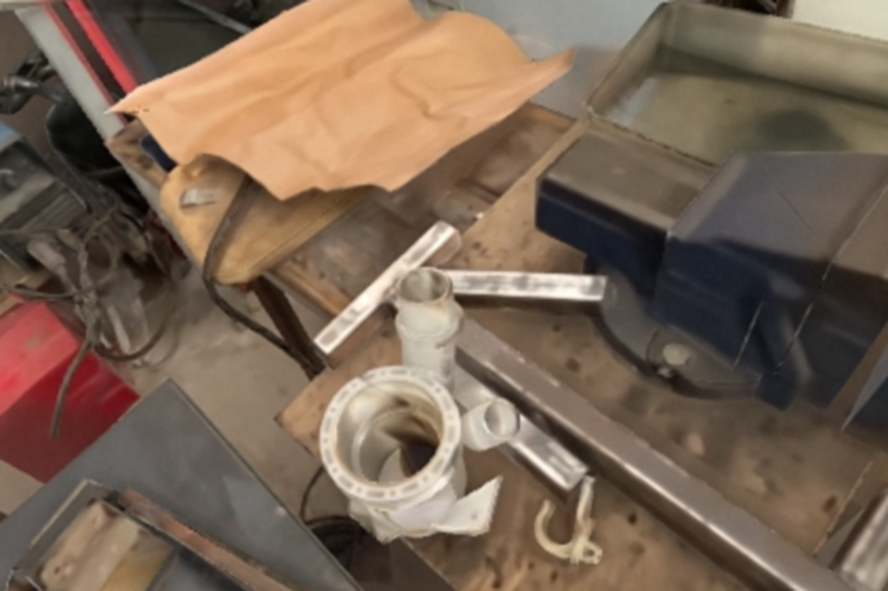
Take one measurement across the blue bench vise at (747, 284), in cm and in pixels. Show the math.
True span ≈ 14.8 cm
Edge pixels: (739, 399), (758, 151)
Span in pixels = √((758 − 739)² + (399 − 151)²) = 249 px
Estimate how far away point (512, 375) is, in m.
0.40
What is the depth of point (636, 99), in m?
0.56
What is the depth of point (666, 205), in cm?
38.7
